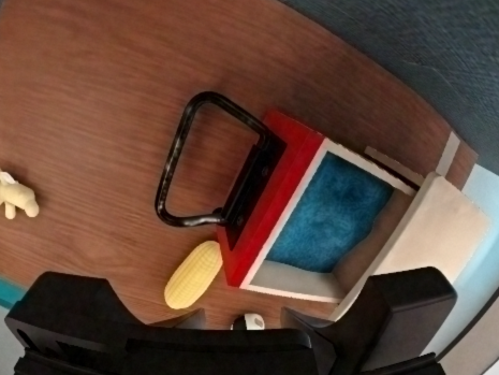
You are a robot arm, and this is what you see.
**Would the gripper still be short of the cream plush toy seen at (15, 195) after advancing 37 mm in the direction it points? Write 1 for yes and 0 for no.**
1

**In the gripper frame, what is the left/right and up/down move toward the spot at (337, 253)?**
right 84 mm, then down 14 mm

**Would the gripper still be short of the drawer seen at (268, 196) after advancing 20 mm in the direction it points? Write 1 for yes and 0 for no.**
1

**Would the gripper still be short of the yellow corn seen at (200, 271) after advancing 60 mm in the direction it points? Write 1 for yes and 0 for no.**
1

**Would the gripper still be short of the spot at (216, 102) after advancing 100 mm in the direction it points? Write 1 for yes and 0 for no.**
0

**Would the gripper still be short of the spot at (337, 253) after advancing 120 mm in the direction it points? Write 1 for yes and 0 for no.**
0

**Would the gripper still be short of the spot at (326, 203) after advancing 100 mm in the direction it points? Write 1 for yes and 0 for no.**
0

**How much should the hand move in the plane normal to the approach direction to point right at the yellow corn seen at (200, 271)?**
left 39 mm, then down 36 mm

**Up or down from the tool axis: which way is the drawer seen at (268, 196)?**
up

